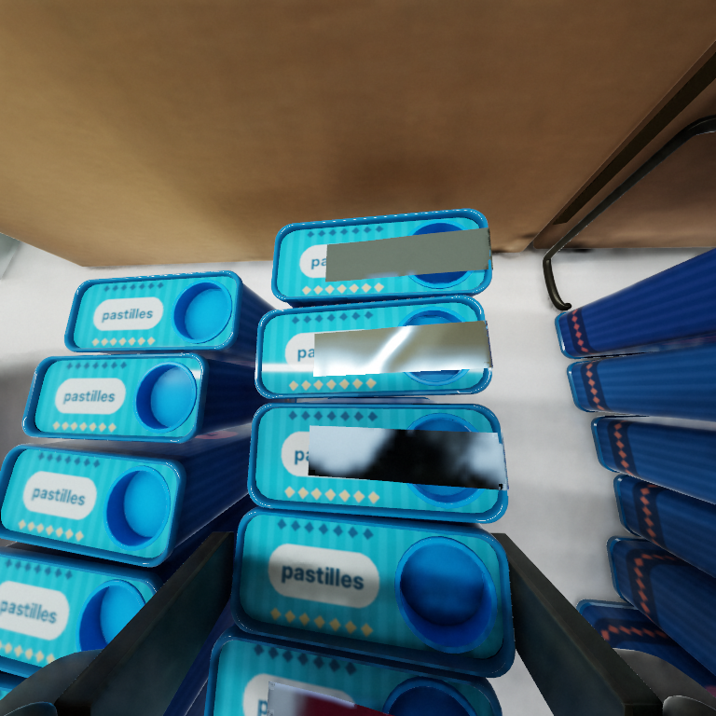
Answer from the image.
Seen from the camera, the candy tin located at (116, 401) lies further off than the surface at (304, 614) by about 0.02 meters.
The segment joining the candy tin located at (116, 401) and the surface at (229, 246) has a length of 0.14 meters.
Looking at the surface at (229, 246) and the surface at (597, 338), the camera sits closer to the surface at (597, 338).
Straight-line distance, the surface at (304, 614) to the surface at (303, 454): 0.05 meters.
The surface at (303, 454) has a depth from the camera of 0.07 meters.
